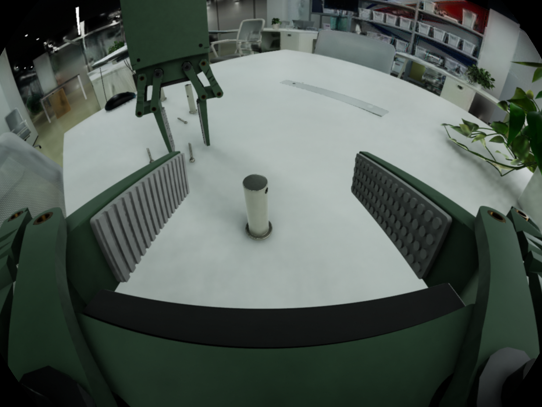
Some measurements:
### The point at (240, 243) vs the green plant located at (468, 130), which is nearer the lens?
the point at (240, 243)

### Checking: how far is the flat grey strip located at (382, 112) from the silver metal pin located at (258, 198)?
~41.9 centimeters

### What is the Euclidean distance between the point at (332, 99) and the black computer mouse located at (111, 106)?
~64.4 centimeters

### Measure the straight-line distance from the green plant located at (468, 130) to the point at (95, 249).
~55.1 centimeters

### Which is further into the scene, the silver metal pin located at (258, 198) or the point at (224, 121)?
the point at (224, 121)

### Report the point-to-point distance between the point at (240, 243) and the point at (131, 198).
~15.2 centimeters

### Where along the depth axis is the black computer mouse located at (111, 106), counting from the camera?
~47.9 centimeters

